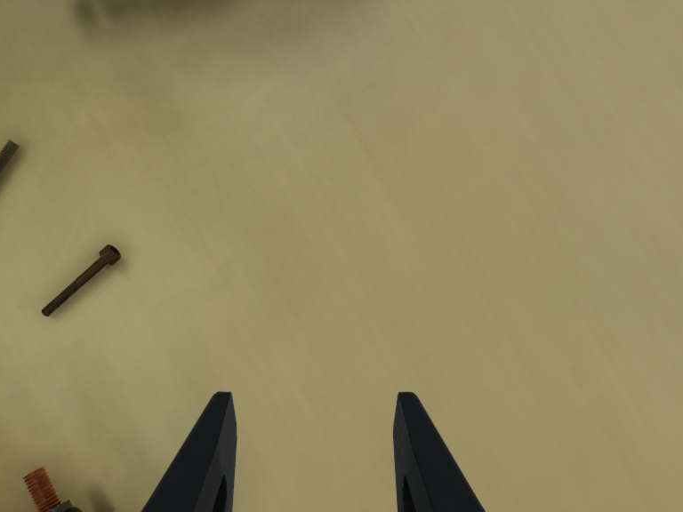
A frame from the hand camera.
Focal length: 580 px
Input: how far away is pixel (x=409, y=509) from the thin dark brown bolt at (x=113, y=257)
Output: 16 cm
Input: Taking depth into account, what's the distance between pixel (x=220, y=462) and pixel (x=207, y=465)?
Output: 1 cm
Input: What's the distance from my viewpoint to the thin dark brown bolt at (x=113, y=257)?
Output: 22 cm
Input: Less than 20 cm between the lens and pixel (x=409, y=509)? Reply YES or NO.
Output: YES
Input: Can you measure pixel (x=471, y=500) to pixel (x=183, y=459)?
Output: 4 cm
